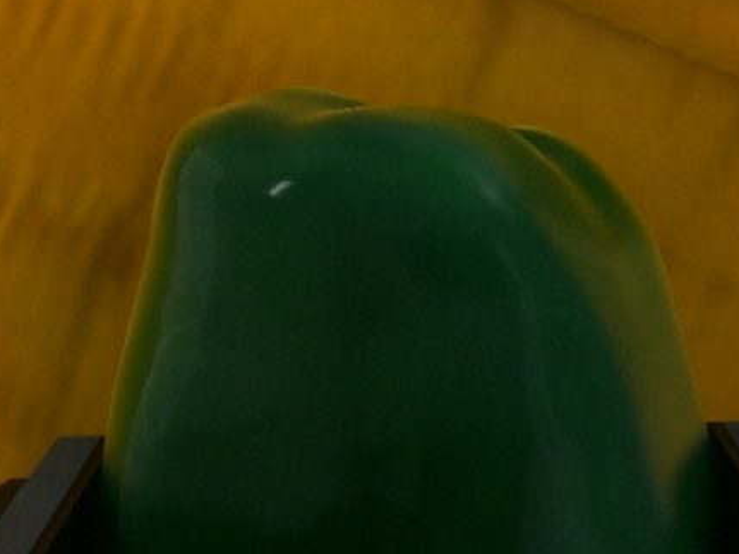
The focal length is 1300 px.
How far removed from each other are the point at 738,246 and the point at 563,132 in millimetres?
36

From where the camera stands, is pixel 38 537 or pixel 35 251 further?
pixel 35 251

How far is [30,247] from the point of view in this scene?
8.76 inches

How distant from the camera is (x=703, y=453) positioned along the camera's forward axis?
0.448 feet

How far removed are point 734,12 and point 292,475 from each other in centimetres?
11.6

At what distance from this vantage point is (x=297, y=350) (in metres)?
0.123

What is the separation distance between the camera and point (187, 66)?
21.4cm

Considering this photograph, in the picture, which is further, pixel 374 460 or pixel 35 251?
pixel 35 251

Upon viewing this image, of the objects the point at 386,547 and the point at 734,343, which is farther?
the point at 734,343

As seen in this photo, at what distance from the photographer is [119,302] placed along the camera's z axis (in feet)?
0.736

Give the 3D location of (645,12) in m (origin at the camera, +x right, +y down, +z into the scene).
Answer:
(0.044, -0.043, 0.207)

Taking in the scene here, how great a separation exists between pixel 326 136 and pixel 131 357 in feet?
0.107

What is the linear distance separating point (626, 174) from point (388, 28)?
0.153 ft

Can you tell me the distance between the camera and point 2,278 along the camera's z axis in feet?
0.734

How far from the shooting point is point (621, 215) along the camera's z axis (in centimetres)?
13.9

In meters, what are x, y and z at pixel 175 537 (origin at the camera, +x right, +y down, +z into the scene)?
(-0.019, 0.025, 0.127)

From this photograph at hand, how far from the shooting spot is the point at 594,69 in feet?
0.699

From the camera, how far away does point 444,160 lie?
0.404 ft

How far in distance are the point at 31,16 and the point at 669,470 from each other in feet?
0.446

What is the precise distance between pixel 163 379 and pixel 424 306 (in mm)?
28

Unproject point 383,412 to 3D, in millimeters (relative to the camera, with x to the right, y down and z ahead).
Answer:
(1, 13, 120)
